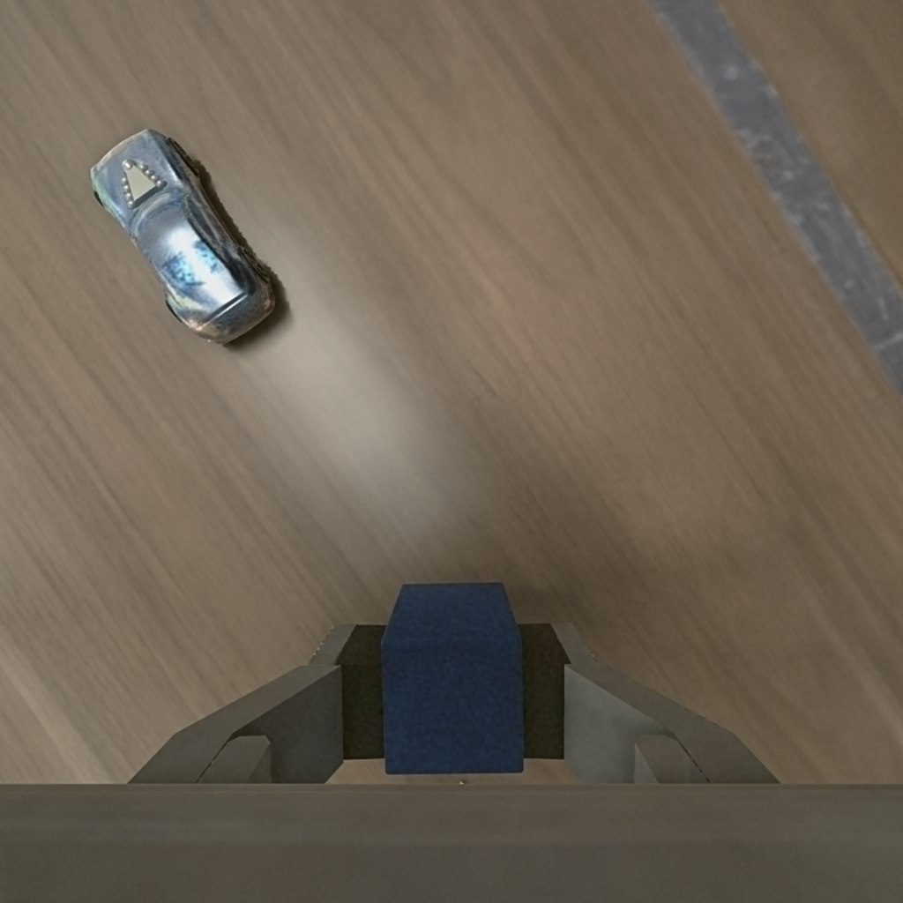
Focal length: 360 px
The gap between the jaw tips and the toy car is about 14.2 cm.
